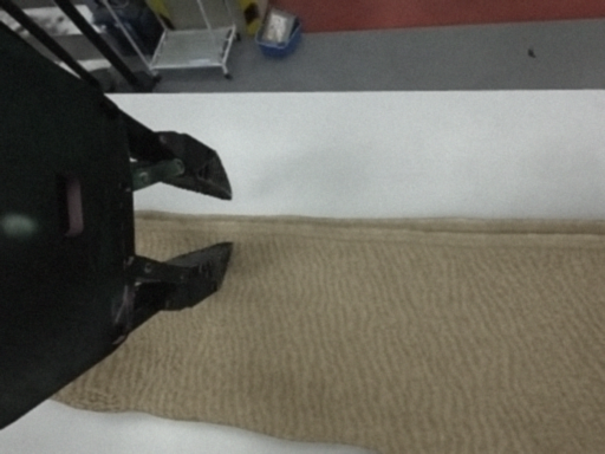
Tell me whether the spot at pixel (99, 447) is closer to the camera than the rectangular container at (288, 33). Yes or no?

yes

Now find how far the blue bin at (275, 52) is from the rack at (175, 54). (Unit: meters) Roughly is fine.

The estimated distance from the blue bin at (275, 52) to the rack at (175, 54) is 0.70 meters.

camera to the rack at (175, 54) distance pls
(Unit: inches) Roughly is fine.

Along the camera's viewing axis, the rack at (175, 54) is 56 inches out.

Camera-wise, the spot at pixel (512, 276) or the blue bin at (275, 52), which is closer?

Looking at the spot at pixel (512, 276) and the blue bin at (275, 52), what sits nearer the lens is the spot at pixel (512, 276).

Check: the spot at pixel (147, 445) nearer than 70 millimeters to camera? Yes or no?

no

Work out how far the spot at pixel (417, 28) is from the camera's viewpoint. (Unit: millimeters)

The spot at pixel (417, 28) sits 1380 millimeters from the camera.

